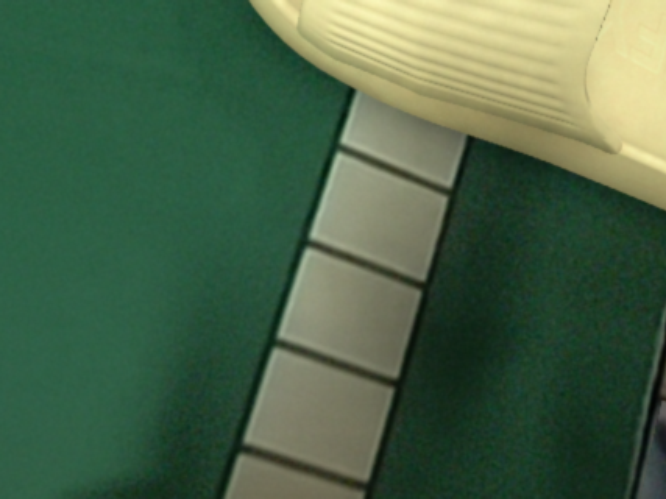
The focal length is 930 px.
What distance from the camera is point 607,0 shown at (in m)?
0.23

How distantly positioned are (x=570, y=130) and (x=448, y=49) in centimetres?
4.5

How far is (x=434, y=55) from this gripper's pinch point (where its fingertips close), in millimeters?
154

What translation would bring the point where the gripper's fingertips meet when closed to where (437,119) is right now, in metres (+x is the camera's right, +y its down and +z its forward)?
(0.032, -0.067, 0.166)

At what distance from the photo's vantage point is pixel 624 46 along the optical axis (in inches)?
11.36

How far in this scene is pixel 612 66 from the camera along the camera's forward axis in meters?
0.29

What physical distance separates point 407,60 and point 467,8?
21 millimetres

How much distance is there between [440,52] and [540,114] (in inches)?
1.34

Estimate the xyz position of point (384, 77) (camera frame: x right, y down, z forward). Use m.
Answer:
(0.014, -0.049, 0.261)

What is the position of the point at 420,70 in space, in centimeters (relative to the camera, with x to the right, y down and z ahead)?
(2.4, -4.8, 25.0)

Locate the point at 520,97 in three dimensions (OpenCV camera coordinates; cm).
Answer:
(5.0, -4.1, 24.9)

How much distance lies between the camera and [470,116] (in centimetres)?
27.1

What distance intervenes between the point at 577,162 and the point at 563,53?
59 millimetres

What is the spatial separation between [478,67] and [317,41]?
46mm

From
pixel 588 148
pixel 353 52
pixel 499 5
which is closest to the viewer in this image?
pixel 499 5

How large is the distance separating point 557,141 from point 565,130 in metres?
0.01

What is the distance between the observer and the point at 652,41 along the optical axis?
0.959 ft

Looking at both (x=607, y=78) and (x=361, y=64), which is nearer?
(x=361, y=64)

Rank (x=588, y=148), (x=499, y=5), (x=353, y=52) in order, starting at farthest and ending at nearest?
(x=588, y=148) → (x=353, y=52) → (x=499, y=5)

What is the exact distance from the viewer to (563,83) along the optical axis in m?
0.24

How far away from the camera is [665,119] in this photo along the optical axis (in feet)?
0.95

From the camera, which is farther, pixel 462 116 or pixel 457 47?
pixel 462 116

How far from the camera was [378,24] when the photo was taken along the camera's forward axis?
24.4 centimetres

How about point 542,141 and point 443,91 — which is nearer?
point 443,91

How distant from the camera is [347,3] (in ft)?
0.80
